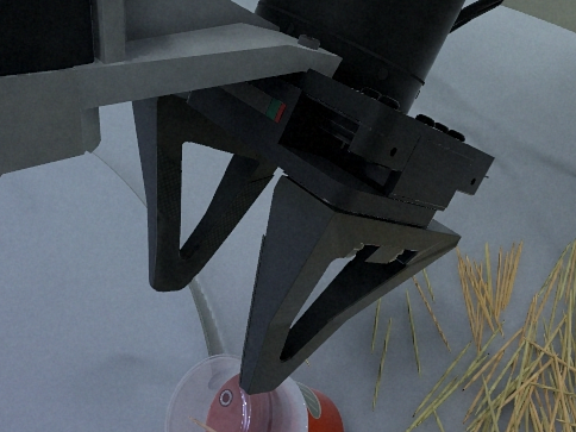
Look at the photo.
> Identify the one closer to the camera: the spot at (177, 219) or the spot at (512, 301). Use a full sentence.
In this photo, of the spot at (177, 219) and the spot at (512, 301), the one closer to the camera is the spot at (177, 219).
> If I'm looking through this camera, how far away is the spot at (91, 189)? Use cm. Tell me briefly.
The spot at (91, 189) sits 37.1 centimeters from the camera.
> Seen from the camera, which is farther off, the spot at (152, 232) or the spot at (81, 33)? Use a full sentence.
Depth comparison of the spot at (152, 232) and the spot at (81, 33): the farther is the spot at (152, 232).
> Find the depth of the spot at (8, 157). Use cm. Answer in a sentence.
The distance from the camera to the spot at (8, 157) comes out to 11.5 centimeters.
> What's the z-distance of the spot at (488, 174) from the camera? Use cm. Use a full sentence.
Along the camera's viewing axis, the spot at (488, 174) is 43.1 centimeters out.
> Calculate the distance from the spot at (488, 174) to the spot at (152, 232). Use cm. Use a full sentence.
The actual distance between the spot at (488, 174) and the spot at (152, 232) is close to 30.2 centimeters.
